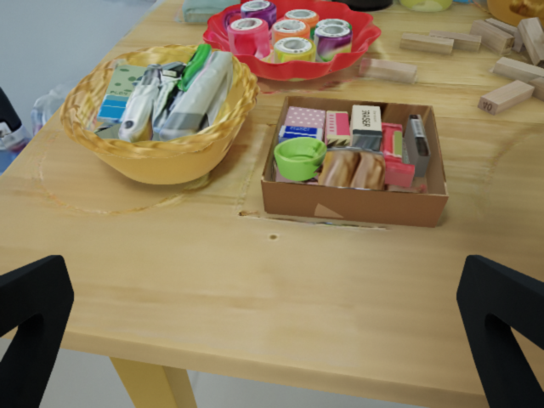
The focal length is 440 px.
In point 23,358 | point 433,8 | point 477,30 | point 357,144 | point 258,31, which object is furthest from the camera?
point 433,8

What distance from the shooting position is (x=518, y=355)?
3.75 inches

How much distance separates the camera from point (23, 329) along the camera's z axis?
99mm

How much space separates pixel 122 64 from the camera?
1.425 ft

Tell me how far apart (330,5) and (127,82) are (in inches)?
13.26

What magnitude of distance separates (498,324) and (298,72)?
16.92 inches

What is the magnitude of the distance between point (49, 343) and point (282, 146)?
0.943 ft

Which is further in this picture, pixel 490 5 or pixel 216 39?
pixel 490 5

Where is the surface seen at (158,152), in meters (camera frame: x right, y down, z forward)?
(-0.083, -0.038, 0.323)

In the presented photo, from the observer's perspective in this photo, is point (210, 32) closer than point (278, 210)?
No

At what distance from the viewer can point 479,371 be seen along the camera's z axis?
101mm

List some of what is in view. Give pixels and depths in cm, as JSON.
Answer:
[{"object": "beige block", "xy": [373, 66], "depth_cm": 51.9}, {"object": "green round container", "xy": [308, 150], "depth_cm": 38.1}, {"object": "white eraser", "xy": [364, 122], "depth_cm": 39.6}]

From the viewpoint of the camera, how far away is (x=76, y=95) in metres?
0.379

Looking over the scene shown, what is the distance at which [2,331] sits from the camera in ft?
0.277

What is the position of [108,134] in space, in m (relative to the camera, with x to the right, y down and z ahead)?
(-0.138, -0.058, 0.370)

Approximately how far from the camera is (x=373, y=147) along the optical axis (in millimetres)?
388

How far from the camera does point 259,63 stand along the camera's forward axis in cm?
47.7

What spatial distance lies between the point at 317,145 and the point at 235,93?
111mm
